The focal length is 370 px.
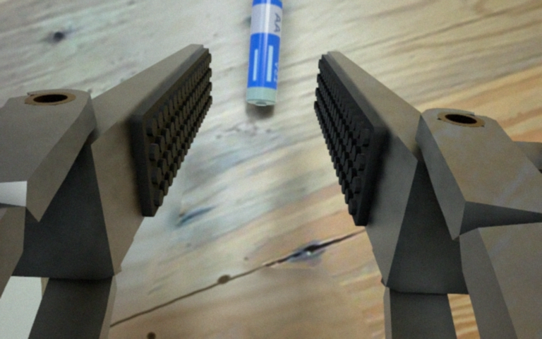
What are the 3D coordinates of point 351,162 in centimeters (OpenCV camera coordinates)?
(1.6, -0.2, 7.5)

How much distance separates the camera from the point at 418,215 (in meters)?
0.051

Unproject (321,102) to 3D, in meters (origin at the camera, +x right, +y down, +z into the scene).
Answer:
(0.016, -0.021, 0.115)

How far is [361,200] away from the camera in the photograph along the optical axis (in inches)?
2.65

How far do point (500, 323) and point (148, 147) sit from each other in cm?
5.7

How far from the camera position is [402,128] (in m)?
0.059

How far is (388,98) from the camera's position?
75mm

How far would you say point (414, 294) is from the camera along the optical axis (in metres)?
0.058

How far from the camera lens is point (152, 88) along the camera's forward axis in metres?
0.073

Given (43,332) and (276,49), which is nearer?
(43,332)

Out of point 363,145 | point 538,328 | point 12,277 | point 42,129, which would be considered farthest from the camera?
point 12,277

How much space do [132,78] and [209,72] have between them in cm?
4.5

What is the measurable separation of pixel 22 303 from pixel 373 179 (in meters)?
0.164

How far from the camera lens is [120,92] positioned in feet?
0.227

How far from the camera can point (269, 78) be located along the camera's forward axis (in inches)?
6.49

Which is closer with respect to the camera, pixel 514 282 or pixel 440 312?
pixel 514 282

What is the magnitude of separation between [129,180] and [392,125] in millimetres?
44
